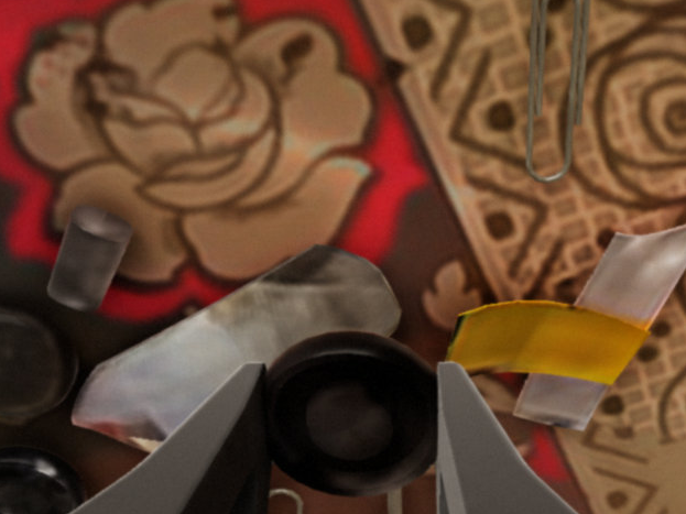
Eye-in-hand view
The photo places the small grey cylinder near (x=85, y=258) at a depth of 17.1cm.
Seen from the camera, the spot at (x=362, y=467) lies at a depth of 13.0cm.
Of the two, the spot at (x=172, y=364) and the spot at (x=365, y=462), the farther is the spot at (x=172, y=364).
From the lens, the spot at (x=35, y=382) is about 18.8cm away.
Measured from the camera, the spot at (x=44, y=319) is 18.6cm away.
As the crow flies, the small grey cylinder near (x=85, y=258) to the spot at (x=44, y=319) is 2.3cm.
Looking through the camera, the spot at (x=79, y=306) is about 17.7cm away.
